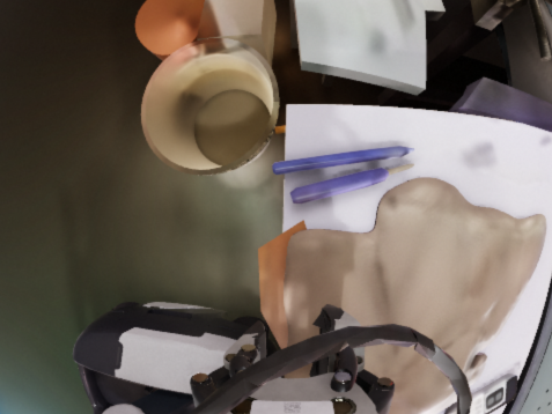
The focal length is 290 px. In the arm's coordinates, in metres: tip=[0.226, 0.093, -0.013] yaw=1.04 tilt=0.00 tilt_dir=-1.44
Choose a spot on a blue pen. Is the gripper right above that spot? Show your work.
Blue pen: at (325, 163)
Going straight down, the gripper lands at: (289, 324)
Error right in the picture ≈ 0.025 m
Error up in the picture ≈ 0.121 m
Picture right, in the arm's axes = (cos(yaw), sin(yaw)) = (cos(1.04), sin(1.04)) = (0.506, 0.862)
Picture up, in the arm's axes = (-sin(yaw), cos(yaw)) = (-0.862, 0.506)
Move = error right × picture right + error up × picture up = 0.025 × (0.506, 0.862) + 0.121 × (-0.862, 0.506) = (-0.092, 0.083) m
New position = tip + move = (0.226, 0.093) + (-0.092, 0.083) = (0.134, 0.176) m
Distance to move = √((-0.092)² + 0.083²) = 0.124 m
Lined up (within 0.02 m)? 0.124 ≥ 0.02, so no
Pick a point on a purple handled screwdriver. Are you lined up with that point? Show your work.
Purple handled screwdriver: at (300, 193)
Going straight down, the gripper lands at: (289, 324)
Error right in the picture ≈ 0.008 m
Error up in the picture ≈ 0.101 m
Picture right, in the arm's axes = (cos(yaw), sin(yaw)) = (cos(1.04), sin(1.04)) = (0.506, 0.862)
Picture up, in the arm's axes = (-sin(yaw), cos(yaw)) = (-0.862, 0.506)
Move = error right × picture right + error up × picture up = 0.008 × (0.506, 0.862) + 0.101 × (-0.862, 0.506) = (-0.083, 0.058) m
New position = tip + move = (0.226, 0.093) + (-0.083, 0.058) = (0.143, 0.151) m
Distance to move = √((-0.083)² + 0.058²) = 0.101 m
Lined up (within 0.02 m)? 0.101 ≥ 0.02, so no
